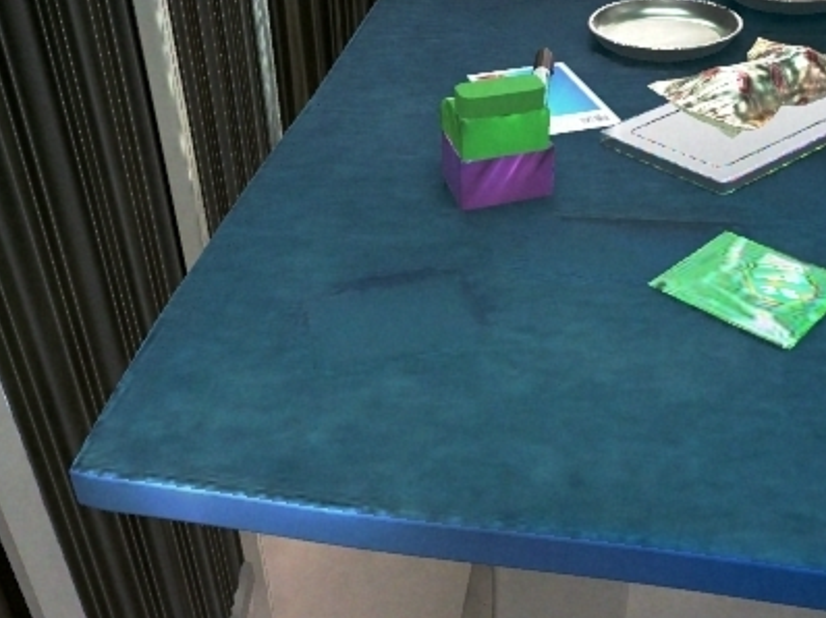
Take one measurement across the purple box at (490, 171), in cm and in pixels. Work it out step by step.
Real span ≈ 8.2 cm
Edge pixels: (442, 171), (553, 171)
Span in pixels = 553 - 442 = 111 px
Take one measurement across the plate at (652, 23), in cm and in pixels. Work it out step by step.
Real span ≈ 13.2 cm
Edge pixels: (591, 29), (740, 29)
Span in pixels = 740 - 591 = 149 px
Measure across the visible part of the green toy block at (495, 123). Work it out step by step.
Real span ≈ 5.2 cm
Edge pixels: (489, 79), (500, 155)
Span in pixels = √((500 - 489)² + (155 - 79)²) = 77 px
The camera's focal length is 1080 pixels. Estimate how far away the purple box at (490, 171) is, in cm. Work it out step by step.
Distance = focal length × real span / span in pixels = 1080 × 8.2 / 111 = 79.8 cm
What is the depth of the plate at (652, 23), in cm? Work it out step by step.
Distance = focal length × real span / span in pixels = 1080 × 13.2 / 149 = 95.7 cm
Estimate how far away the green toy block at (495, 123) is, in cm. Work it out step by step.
Distance = focal length × real span / span in pixels = 1080 × 5.2 / 77 = 72.9 cm
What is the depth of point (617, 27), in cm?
102.5
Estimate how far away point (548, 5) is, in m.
1.096
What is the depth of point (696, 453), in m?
0.546
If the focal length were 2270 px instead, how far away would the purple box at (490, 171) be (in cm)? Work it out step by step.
Distance = focal length × real span / span in pixels = 2270 × 8.2 / 111 = 167.7 cm
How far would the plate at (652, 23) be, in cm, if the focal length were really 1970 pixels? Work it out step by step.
Distance = focal length × real span / span in pixels = 1970 × 13.2 / 149 = 174.5 cm
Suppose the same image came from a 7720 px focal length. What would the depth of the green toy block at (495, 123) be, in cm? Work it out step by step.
Distance = focal length × real span / span in pixels = 7720 × 5.2 / 77 = 521.4 cm
